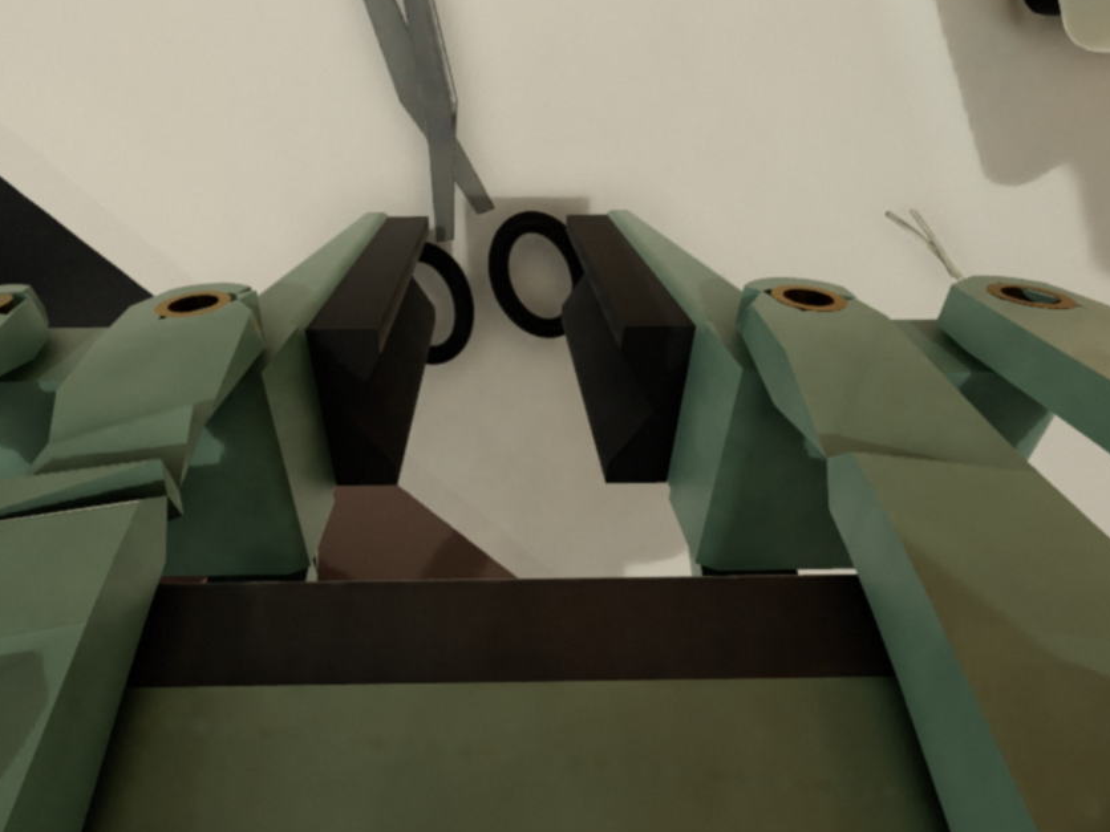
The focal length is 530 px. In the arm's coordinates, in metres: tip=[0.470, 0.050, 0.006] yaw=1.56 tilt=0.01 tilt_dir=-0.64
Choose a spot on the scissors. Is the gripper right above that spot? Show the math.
Scissors: at (436, 90)
Spot straight below the gripper: (498, 240)
Offset right in the image: about -0.012 m
Offset up in the image: about 0.031 m
Image right, in the arm's axes = (cos(yaw), sin(yaw)) = (cos(1.56), sin(1.56)) = (0.011, 1.000)
Image up, in the arm's axes = (-sin(yaw), cos(yaw)) = (-1.000, 0.011)
Move = offset right * image right + offset up * image up = -0.012 * (0.011, 1.000) + 0.031 * (-1.000, 0.011) = (-0.031, -0.012) m
New position = tip + move = (0.470, 0.050) + (-0.031, -0.012) = (0.439, 0.038) m
Length of the move = sqrt((-0.031)^2 + (-0.012)^2) = 0.033 m
Lined up (within 0.02 m)? 0.033 >= 0.02, so no
